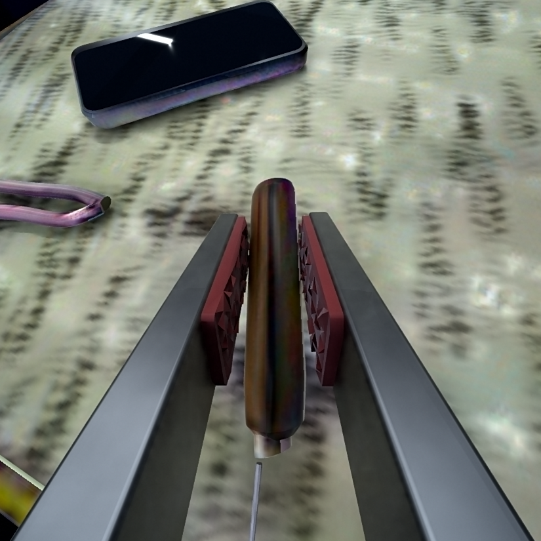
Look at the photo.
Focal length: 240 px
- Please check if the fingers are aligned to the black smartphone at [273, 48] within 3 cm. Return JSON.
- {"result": false}
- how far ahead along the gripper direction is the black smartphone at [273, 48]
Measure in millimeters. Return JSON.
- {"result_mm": 120}
